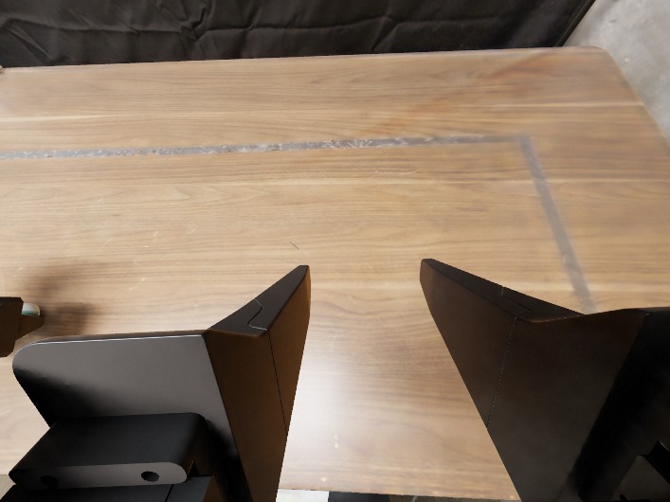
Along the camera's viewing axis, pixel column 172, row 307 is 374mm out.
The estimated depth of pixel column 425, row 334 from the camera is 345mm.
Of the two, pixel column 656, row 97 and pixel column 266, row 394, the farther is pixel column 656, row 97.
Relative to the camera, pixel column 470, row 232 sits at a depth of 400mm.
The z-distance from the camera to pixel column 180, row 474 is 38mm.
